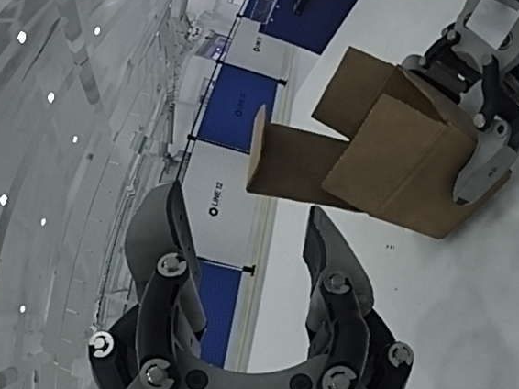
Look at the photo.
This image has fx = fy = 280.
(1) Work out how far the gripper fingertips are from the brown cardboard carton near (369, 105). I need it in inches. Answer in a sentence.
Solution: It's 5.1 in.
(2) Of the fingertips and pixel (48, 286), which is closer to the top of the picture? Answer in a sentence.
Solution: The fingertips are nearer the top of the picture than pixel (48, 286).
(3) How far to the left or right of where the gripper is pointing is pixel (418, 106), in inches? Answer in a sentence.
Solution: My estimate is 5.0 in right.
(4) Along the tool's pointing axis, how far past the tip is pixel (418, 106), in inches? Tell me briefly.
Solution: Roughly 3.8 in ahead of the tips.
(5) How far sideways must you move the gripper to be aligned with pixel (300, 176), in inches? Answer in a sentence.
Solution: My estimate is 1.1 in right.
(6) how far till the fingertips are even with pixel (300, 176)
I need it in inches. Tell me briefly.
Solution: 1.8 in in the pointing direction.
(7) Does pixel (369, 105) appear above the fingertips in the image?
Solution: Yes.
